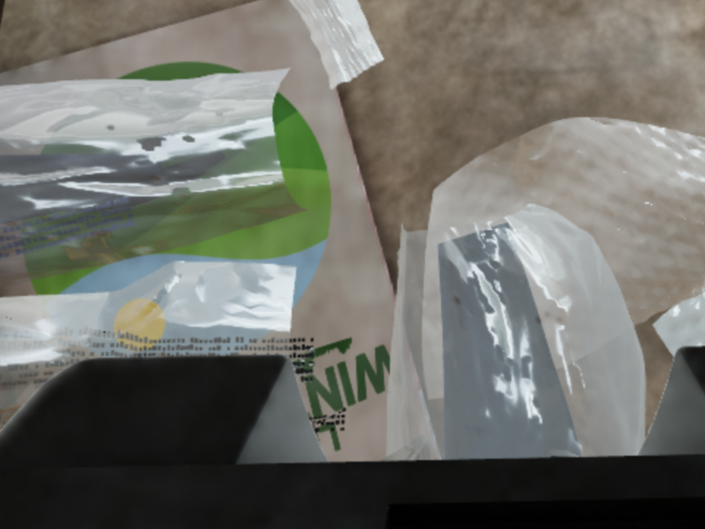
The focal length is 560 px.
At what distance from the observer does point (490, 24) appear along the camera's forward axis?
22.8 cm

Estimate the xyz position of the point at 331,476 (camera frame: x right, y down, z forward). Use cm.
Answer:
(0.0, 1.3, 4.0)

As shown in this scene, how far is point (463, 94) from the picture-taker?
232 mm

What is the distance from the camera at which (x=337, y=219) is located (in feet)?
0.792

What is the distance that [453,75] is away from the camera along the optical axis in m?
0.233

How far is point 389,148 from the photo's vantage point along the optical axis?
0.786 ft

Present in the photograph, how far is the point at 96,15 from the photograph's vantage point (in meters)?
0.267

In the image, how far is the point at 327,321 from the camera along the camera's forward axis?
0.797ft

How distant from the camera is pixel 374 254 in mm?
238

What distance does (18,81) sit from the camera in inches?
10.67
